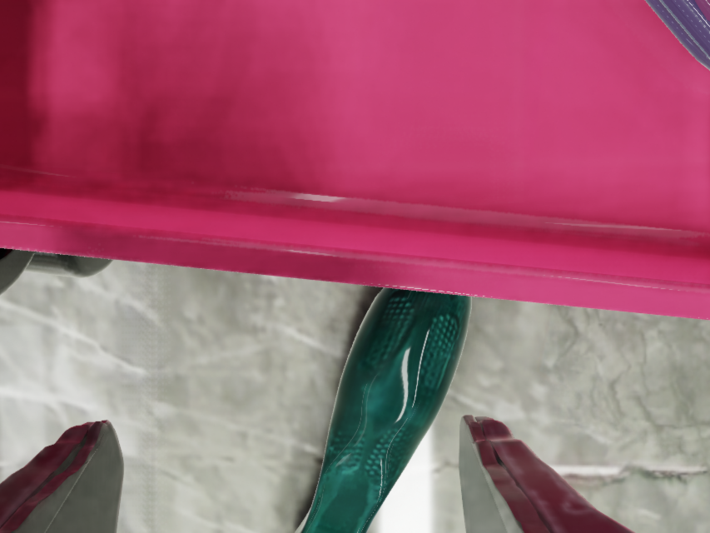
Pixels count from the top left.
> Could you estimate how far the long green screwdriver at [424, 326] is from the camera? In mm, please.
About 237 mm.
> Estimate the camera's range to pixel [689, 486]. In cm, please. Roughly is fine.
About 26 cm.
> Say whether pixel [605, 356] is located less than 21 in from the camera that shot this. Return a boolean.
True
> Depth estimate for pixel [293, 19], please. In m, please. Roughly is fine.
About 0.19 m.
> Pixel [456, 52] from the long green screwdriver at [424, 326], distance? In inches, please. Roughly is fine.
About 3 in.
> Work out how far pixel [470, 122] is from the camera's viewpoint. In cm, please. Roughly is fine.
About 19 cm.
